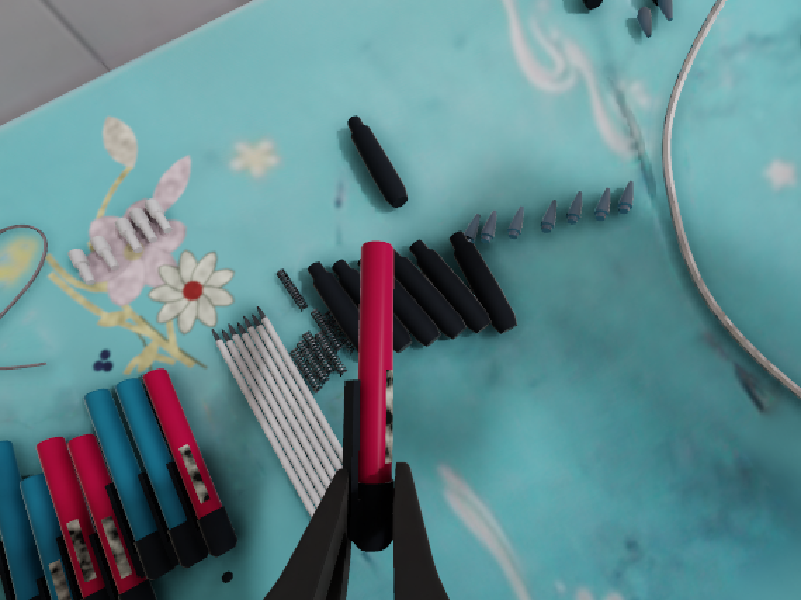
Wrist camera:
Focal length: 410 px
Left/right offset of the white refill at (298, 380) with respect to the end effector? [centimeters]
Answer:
left 4.1 centimeters
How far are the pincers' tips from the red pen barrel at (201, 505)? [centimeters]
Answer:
9.9 centimeters
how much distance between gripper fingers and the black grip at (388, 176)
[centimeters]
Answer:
13.9 centimeters
